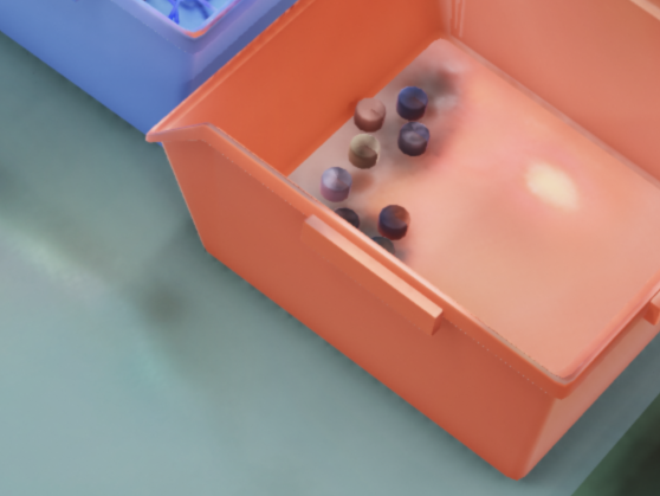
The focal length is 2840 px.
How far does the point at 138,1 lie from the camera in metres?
0.773

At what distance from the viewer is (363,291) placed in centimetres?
76.2

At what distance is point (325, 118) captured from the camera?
833mm

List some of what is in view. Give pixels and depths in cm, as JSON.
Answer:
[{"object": "small beige-brown cylinder", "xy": [360, 146], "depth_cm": 82.6}]

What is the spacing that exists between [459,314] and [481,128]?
12.7 centimetres

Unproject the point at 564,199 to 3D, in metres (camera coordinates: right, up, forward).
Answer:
(0.069, 0.014, 0.831)

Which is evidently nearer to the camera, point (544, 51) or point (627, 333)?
point (627, 333)

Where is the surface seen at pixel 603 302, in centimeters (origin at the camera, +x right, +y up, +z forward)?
(7.8, -1.6, 81.2)

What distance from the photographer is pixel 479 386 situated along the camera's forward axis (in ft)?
2.473

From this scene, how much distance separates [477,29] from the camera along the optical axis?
0.850m

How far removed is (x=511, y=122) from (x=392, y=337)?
10.5cm

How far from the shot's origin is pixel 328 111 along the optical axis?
832 mm

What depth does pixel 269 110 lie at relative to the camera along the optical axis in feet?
2.664

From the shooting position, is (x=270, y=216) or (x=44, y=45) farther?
(x=44, y=45)

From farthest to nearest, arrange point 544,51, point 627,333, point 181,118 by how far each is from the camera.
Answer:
1. point 544,51
2. point 181,118
3. point 627,333

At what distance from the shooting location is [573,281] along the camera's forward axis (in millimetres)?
815

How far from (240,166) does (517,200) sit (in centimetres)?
11.0

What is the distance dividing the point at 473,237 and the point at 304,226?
0.296 ft
